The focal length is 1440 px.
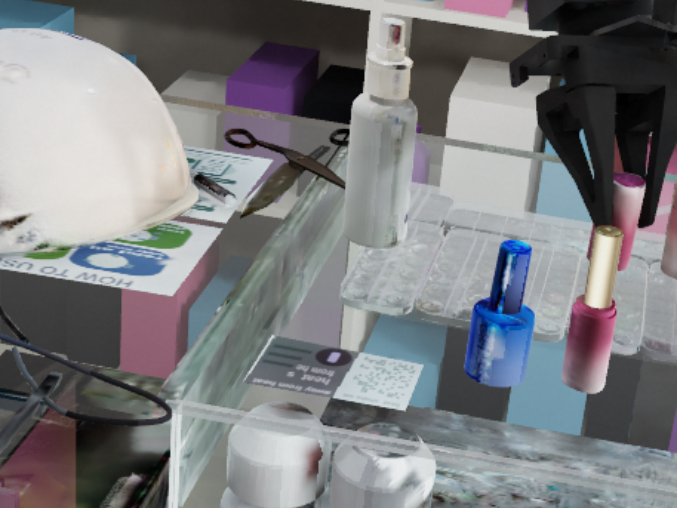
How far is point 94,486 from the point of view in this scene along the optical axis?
2.996 feet

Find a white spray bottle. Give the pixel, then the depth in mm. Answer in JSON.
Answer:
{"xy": [371, 135], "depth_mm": 910}

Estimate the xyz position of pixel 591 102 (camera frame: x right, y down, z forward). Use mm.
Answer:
(137, -82, 771)

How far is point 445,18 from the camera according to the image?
7.546 feet

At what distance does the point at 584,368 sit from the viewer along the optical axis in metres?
0.787

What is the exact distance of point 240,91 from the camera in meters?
2.455

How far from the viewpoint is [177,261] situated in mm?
909

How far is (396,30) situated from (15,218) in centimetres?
25.7

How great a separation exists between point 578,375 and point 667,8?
0.683 ft

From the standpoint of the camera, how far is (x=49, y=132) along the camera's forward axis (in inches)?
35.55

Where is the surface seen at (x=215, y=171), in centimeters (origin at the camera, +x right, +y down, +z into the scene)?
(-8.7, -6.0, 104.7)

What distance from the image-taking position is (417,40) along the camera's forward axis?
2660 mm

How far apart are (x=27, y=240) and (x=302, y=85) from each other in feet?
5.565

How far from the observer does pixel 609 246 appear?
76.0 cm

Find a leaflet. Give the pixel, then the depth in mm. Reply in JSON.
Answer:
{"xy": [148, 262], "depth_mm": 904}
